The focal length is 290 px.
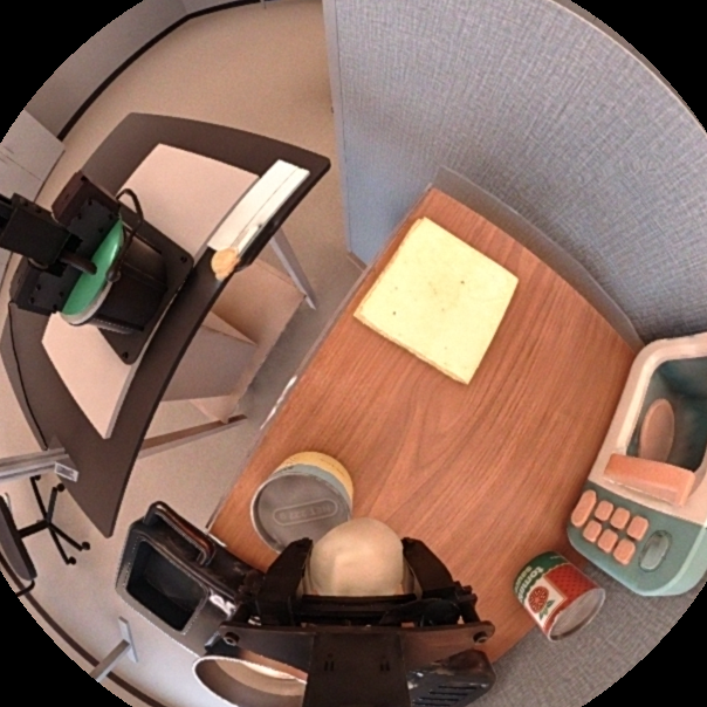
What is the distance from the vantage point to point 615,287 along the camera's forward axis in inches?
9.08

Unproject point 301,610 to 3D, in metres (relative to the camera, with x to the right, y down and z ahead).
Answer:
(-0.021, 0.101, 0.079)

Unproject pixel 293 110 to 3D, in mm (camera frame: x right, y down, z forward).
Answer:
(-311, -1238, 1070)

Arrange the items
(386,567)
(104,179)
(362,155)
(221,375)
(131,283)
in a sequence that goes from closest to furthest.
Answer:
(386,567), (131,283), (104,179), (362,155), (221,375)

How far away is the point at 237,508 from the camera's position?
21.2 cm

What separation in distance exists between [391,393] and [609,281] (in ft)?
0.968

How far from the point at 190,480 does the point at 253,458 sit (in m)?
0.974

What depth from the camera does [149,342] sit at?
0.764 feet

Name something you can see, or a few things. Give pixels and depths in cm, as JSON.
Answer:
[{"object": "red tomato sauce can", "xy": [550, 570], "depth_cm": 16.8}, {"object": "yellow cloth", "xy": [439, 270], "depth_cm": 22.0}]

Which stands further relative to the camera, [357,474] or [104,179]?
[104,179]

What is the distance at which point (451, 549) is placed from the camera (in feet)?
0.669

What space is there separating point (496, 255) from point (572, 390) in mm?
147

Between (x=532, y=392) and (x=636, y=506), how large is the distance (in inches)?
5.82

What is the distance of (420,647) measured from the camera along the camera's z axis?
61mm

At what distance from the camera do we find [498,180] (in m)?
0.277

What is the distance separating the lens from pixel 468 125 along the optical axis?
0.238 metres

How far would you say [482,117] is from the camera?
0.214 metres

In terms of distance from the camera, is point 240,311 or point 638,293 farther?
point 240,311
